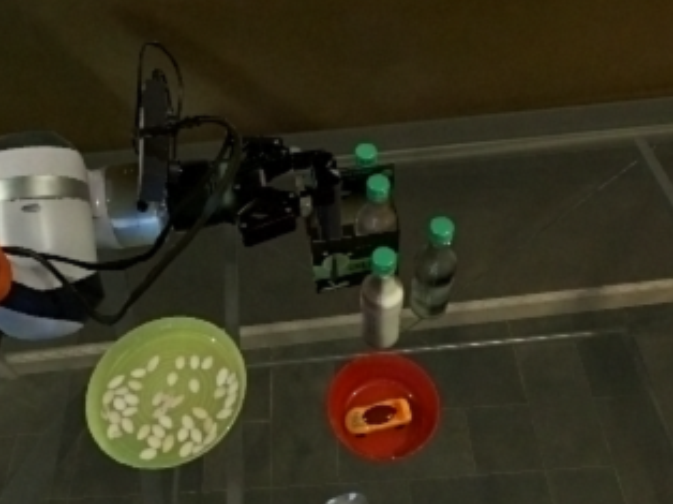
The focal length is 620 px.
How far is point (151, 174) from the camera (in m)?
0.541
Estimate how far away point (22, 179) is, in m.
0.516
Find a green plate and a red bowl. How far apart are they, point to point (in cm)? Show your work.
Green plate: pixel (144, 344), depth: about 77.0 cm
Red bowl: pixel (376, 378), depth: about 72.3 cm
Gap across the image: about 28.6 cm
Depth gap = 77.0 - 72.3 = 4.7 cm
Distance = sqrt(gap across the image^2 + depth gap^2) = sqrt(28.6^2 + 4.7^2) = 29.0 cm
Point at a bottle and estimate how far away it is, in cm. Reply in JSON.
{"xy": [380, 333], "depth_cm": 72.0}
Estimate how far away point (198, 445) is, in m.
0.687
